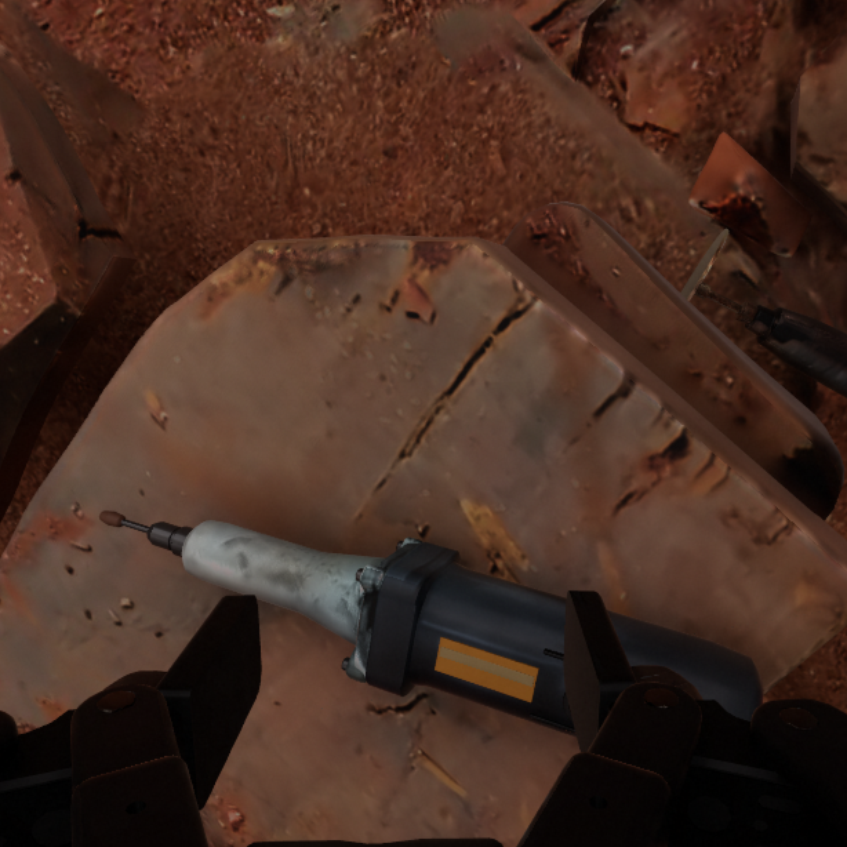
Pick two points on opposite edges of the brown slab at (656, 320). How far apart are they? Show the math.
True size ≈ 22.7 cm
Opposite edges: (530, 212), (844, 483)
Size in the image = sqrt((844 - 530)^2 + (483 - 212)^2) = 415 px
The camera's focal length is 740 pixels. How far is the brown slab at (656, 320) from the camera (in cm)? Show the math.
Distance = focal length * true size / size in the image = 740 * 22.7 / 415 = 40.5 cm
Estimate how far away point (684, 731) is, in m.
0.102
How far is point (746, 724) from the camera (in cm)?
11.1
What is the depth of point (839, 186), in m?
0.507
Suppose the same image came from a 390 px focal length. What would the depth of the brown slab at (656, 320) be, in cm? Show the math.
Distance = focal length * true size / size in the image = 390 * 22.7 / 415 = 21.3 cm
